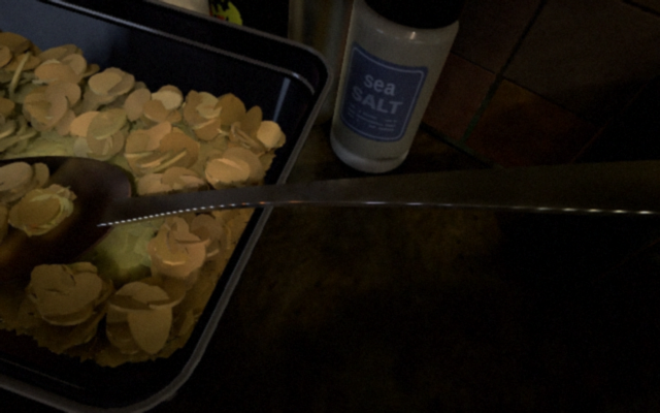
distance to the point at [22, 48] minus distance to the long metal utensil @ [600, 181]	0.076 metres
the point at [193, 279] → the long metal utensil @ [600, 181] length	0.116 metres
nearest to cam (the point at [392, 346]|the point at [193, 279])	the point at [193, 279]
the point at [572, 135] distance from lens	0.196 metres
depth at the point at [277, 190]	0.118 metres
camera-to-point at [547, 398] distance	0.165 metres
